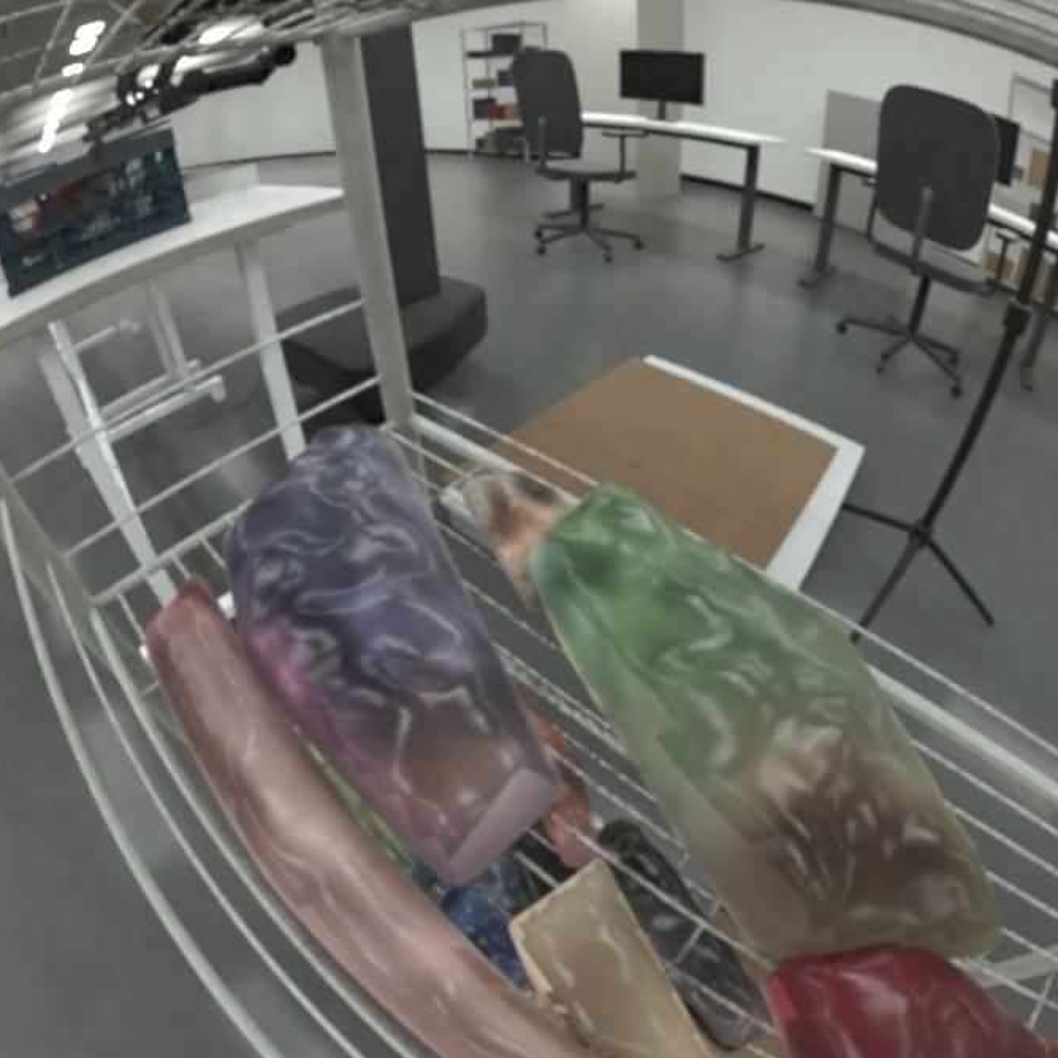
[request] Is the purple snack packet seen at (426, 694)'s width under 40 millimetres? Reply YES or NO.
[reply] NO
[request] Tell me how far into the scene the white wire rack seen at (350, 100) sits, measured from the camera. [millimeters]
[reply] ~247 millimetres
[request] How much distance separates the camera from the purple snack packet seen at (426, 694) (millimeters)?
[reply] ~176 millimetres
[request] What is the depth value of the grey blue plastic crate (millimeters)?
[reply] ~648 millimetres
